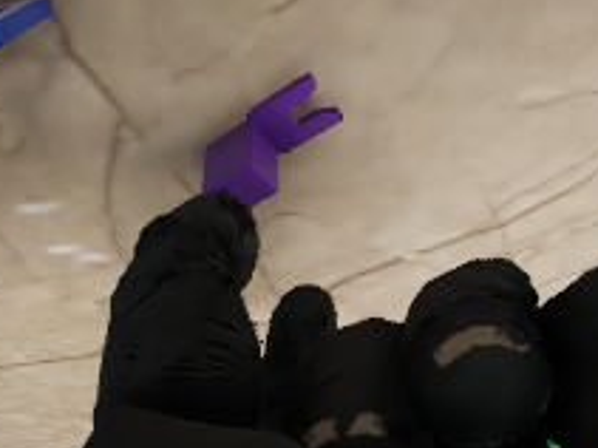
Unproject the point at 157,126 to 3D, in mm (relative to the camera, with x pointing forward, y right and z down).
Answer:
(155, -43, -29)

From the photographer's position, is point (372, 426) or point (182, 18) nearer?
point (372, 426)

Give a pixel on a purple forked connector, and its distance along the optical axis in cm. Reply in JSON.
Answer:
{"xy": [253, 143], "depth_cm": 14.7}

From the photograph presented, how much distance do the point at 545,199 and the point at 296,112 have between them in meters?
0.104

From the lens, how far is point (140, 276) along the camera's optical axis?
7.5 cm

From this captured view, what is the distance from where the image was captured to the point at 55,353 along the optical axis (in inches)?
9.37

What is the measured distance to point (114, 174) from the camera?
0.166m

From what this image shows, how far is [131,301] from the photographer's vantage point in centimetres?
7.0

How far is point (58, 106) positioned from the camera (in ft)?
0.477

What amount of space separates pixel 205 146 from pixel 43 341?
13.9 cm

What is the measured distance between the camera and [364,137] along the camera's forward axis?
0.537 feet

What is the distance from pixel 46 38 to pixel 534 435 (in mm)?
146

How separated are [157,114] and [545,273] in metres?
0.179

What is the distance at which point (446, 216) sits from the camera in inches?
7.58

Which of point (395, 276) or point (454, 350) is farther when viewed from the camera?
point (395, 276)

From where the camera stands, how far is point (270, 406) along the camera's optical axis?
0.425 feet

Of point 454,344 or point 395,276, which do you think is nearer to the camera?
point 454,344

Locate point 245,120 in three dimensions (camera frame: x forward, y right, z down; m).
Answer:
(0.154, -0.016, -0.030)
